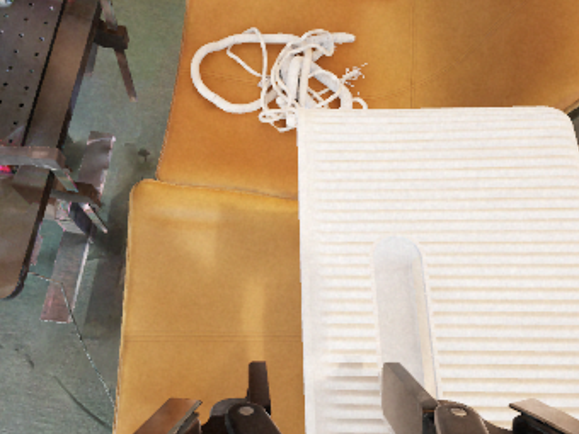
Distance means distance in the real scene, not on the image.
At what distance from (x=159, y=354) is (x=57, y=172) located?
26.8 centimetres

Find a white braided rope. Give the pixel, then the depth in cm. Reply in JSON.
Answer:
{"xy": [247, 109], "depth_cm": 66.0}

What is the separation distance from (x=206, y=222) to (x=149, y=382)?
23.4 centimetres

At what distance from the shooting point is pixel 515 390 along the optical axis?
187 millimetres

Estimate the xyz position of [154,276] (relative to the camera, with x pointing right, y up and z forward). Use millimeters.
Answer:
(-197, -86, 528)

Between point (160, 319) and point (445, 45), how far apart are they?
2.023ft

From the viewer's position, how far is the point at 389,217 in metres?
0.217

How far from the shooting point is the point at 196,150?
1.949 feet

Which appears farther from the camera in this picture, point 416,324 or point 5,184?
point 416,324

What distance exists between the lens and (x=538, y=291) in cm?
20.4

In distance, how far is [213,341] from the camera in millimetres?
530

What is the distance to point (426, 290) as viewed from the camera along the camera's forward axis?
20.2 cm

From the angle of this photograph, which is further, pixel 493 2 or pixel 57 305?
pixel 57 305

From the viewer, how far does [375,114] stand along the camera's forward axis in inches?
9.65

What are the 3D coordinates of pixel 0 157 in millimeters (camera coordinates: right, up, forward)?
(-321, 65, 403)

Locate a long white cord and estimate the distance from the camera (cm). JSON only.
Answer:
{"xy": [276, 74], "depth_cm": 65.8}

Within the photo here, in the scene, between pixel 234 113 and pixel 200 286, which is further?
pixel 234 113

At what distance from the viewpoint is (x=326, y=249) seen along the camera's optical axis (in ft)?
0.682

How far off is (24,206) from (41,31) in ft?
0.794
